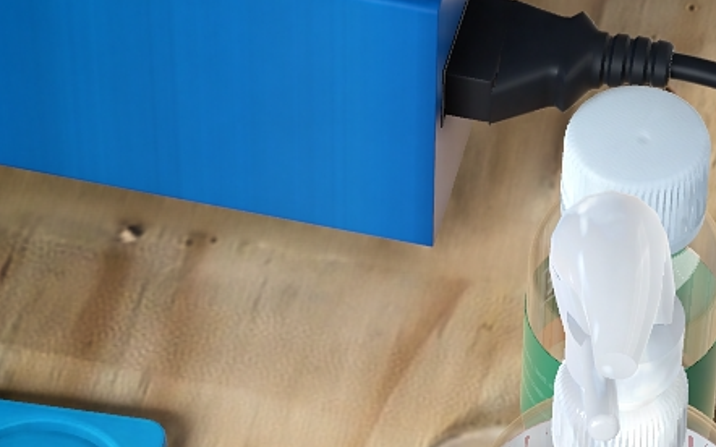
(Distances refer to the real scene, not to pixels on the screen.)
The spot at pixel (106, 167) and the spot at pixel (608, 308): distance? about 258 millimeters
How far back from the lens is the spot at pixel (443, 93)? about 929 millimeters
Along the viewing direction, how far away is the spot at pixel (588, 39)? about 930 millimeters
